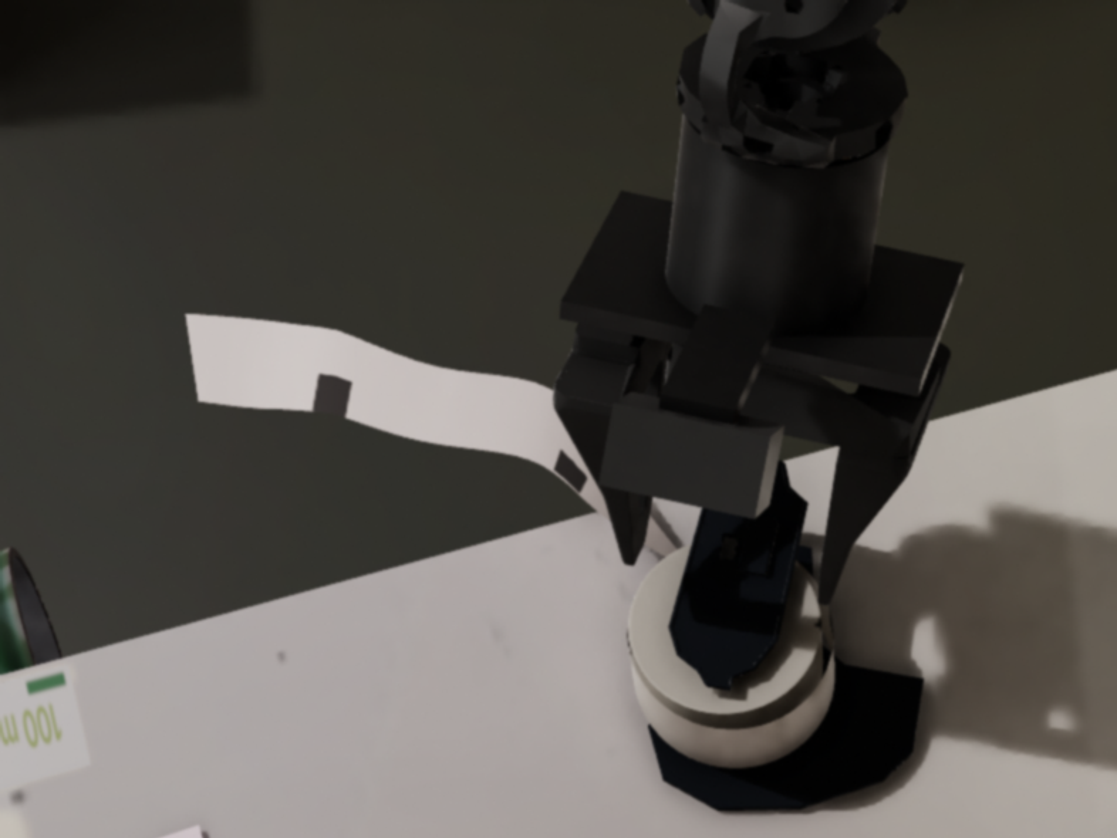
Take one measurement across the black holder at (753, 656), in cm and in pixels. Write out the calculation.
Real size ≈ 9.6 cm
Edge pixels: (700, 513), (824, 802)
Apparent size = √((824 − 700)² + (802 − 513)²) = 314 px
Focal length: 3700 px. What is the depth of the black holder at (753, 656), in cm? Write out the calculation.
Distance from the camera = focal length × real size ÷ apparent size = 3700 × 9.6 ÷ 314 = 113.1 cm
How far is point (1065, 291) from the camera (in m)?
2.25
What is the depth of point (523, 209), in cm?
228.3
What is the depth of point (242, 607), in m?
2.18
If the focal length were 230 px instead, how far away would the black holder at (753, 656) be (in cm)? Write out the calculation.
Distance from the camera = focal length × real size ÷ apparent size = 230 × 9.6 ÷ 314 = 7.0 cm
